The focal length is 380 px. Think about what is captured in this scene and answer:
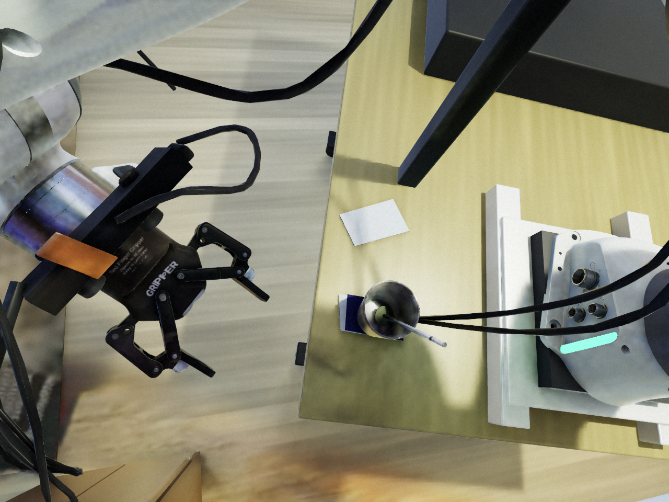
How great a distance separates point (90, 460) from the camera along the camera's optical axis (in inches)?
43.42

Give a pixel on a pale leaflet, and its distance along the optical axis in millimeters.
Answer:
(373, 224), 545 millimeters

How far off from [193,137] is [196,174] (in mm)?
1190

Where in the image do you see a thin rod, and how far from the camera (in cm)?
[382,316], 49.3 cm

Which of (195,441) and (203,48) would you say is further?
(203,48)

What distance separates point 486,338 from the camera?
0.525 metres

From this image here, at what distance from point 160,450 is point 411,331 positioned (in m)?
1.061

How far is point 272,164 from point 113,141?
57.9 centimetres

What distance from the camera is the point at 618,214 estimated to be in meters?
0.631

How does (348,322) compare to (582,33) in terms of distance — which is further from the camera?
(582,33)

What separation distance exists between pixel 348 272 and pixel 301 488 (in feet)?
3.160

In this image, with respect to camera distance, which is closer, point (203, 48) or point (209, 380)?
point (209, 380)

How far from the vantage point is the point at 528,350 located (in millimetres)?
488

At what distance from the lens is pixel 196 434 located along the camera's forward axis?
1169mm

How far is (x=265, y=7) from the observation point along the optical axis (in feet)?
5.667

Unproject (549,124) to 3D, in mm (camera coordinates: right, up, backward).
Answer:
(372, 219, -665)

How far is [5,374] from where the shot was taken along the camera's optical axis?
112.5 centimetres

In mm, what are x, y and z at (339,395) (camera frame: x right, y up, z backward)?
(7, -177, -469)

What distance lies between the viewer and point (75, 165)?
32.2 cm
